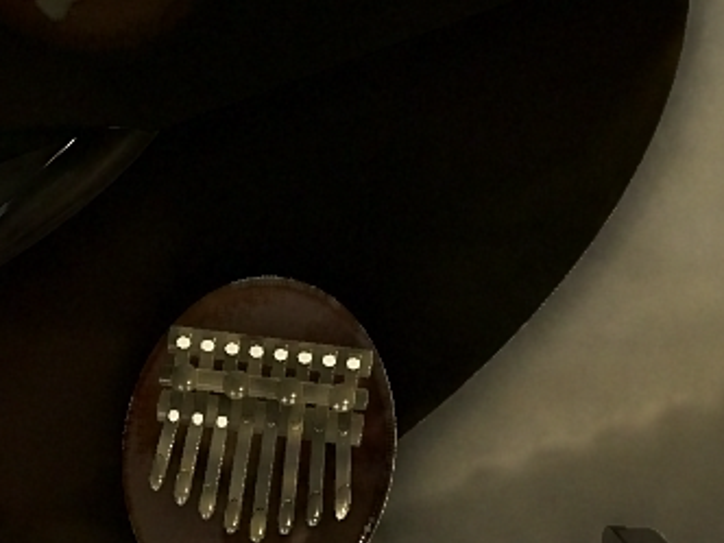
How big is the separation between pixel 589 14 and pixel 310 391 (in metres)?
0.10

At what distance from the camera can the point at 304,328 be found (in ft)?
0.54

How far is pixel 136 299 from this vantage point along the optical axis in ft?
0.59

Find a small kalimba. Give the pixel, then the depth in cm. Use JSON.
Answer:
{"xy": [269, 387], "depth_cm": 15.4}

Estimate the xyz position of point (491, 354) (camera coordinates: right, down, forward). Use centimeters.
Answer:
(2.9, 1.9, 18.3)

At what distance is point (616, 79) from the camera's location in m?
0.18

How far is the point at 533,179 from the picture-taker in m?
0.18

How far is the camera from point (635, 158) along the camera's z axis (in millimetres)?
185

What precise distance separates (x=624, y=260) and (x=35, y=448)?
14.1cm

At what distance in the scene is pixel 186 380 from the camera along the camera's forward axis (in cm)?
15.3

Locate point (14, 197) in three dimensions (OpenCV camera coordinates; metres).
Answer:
(-0.056, -0.012, 0.130)

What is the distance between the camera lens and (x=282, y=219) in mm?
181

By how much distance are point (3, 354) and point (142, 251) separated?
1.53 inches

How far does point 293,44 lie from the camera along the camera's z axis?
12.5cm

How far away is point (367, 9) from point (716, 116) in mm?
108
